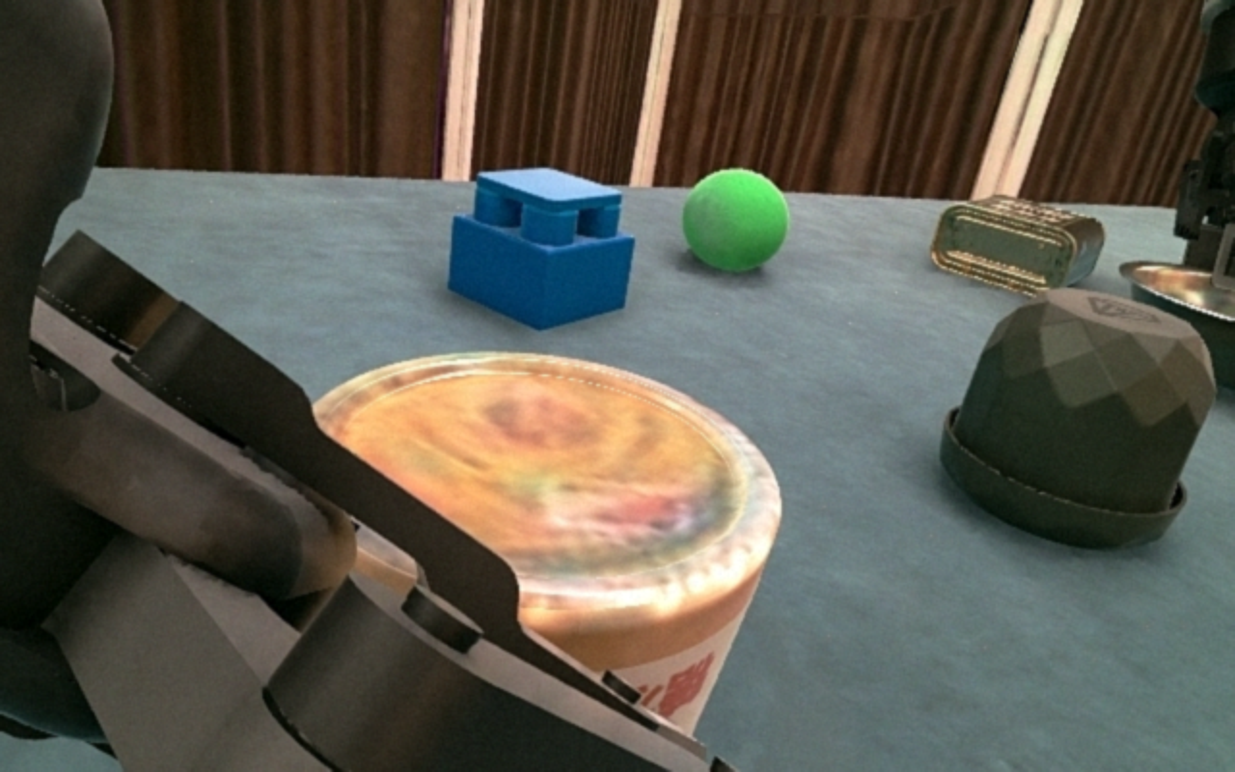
Question: 4 centimeters: is the green ball wider than that?
Answer: yep

Question: Report the depth value at the blue toy brick. I need it in cm. Just the number.
Answer: 39.3

Question: What is the depth value of the green ball in cm? Just the number.
Answer: 50.2

Question: What's the blue toy brick's width in cm? Just the number.
Answer: 8.8

